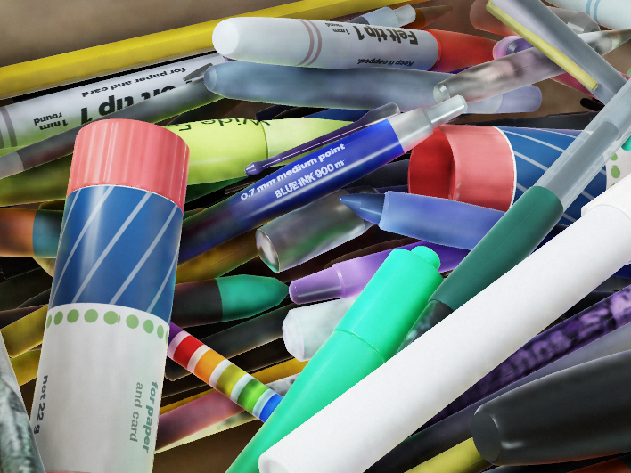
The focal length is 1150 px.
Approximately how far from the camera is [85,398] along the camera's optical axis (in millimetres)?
231

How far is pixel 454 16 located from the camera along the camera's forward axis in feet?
1.184

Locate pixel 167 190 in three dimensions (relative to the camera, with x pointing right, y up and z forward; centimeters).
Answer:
(-3.3, 1.0, 25.3)

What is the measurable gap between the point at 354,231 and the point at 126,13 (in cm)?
8.9

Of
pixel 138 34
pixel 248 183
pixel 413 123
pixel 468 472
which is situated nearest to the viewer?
pixel 468 472

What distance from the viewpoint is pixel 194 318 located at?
0.277m

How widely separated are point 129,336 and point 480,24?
169 millimetres

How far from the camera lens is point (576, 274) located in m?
0.246

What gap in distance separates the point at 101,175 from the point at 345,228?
0.193 ft

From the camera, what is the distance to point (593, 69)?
29.4 centimetres

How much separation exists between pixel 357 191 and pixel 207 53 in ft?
0.209

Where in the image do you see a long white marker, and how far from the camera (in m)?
[475, 353], 0.230 m

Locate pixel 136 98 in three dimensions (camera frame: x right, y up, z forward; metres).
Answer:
(-0.045, 0.035, 0.292)

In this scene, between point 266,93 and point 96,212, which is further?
point 266,93

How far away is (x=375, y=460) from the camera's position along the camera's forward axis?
0.217 metres

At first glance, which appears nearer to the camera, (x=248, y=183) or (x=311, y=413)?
(x=311, y=413)

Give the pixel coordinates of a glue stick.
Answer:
[129,185]

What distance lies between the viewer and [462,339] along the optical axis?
23.0cm

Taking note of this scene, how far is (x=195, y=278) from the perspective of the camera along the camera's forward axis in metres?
0.280
